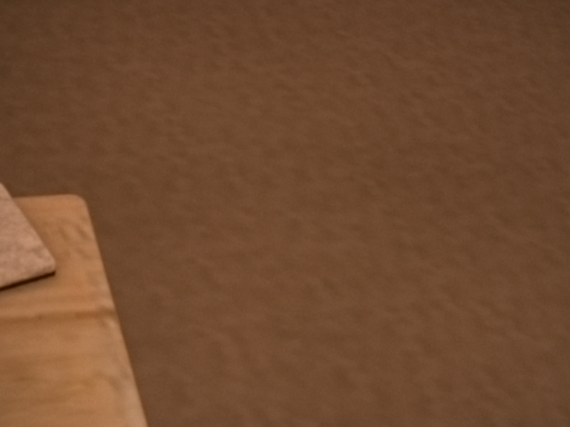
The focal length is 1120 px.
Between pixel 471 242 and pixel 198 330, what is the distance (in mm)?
471

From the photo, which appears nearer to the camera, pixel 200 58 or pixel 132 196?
pixel 132 196

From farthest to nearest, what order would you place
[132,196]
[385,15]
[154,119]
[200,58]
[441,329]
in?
[385,15] > [200,58] > [154,119] > [132,196] > [441,329]

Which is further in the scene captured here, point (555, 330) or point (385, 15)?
point (385, 15)

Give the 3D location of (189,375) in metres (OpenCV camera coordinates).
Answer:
(-0.117, 0.199, 1.378)

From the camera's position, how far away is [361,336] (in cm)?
148.2

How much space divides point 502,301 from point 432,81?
0.562 meters

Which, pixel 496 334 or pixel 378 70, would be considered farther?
pixel 378 70

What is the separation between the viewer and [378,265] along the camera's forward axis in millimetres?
1598

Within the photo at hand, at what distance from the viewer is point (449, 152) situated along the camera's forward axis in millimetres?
1849

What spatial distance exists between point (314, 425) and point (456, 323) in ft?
0.954

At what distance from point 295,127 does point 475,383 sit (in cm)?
56.8

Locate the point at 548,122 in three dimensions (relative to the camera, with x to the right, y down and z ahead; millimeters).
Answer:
(467, -162, 1976)

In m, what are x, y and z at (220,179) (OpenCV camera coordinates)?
(-0.097, -0.051, 1.684)

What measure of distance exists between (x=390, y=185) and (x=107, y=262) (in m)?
0.484

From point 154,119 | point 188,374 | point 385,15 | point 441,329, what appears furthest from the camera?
point 385,15

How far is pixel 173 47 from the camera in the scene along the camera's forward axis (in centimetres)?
194.0

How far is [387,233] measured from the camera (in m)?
1.658

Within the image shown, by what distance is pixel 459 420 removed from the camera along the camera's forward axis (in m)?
1.399

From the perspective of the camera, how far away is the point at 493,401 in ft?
4.707

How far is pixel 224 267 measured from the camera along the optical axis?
1538 millimetres

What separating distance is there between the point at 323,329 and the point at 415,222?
0.291 meters

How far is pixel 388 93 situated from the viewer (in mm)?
1955
